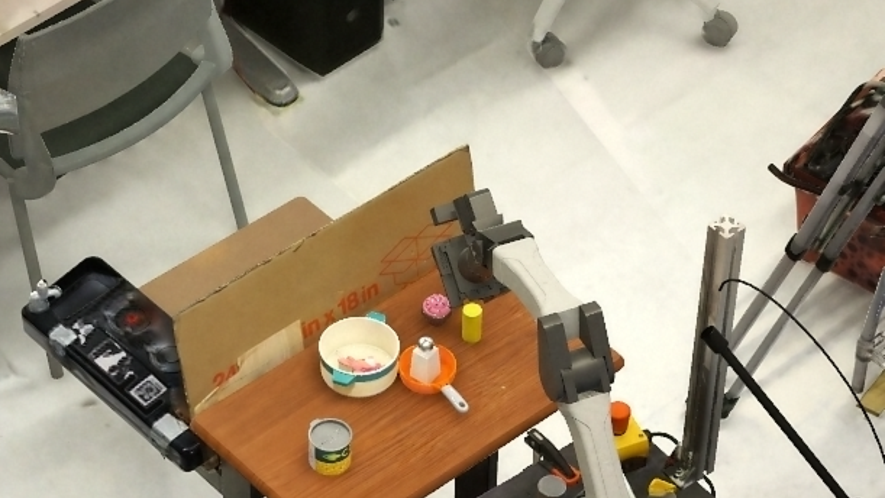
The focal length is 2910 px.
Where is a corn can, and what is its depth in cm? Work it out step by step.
Pixel: (341, 456)
Opposite edges: (308, 457), (350, 457)
Size in the image = 350 - 308 = 42 px
True size ≈ 6.3 cm
Distance from the camera = focal length * true size / size in the image = 2910 * 6.3 / 42 = 436.5 cm
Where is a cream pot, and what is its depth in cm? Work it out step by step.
Pixel: (345, 339)
Opposite edges: (321, 367), (399, 346)
Size in the image = sqrt((399 - 321)^2 + (367 - 346)^2) = 81 px
True size ≈ 12.6 cm
Distance from the camera = focal length * true size / size in the image = 2910 * 12.6 / 81 = 452.7 cm
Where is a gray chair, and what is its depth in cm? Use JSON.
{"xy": [122, 48], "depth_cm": 526.1}
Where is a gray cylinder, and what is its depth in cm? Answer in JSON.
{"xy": [549, 495], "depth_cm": 431.9}
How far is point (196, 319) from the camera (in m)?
4.443
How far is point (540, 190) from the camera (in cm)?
595.2
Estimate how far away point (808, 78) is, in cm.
619.2
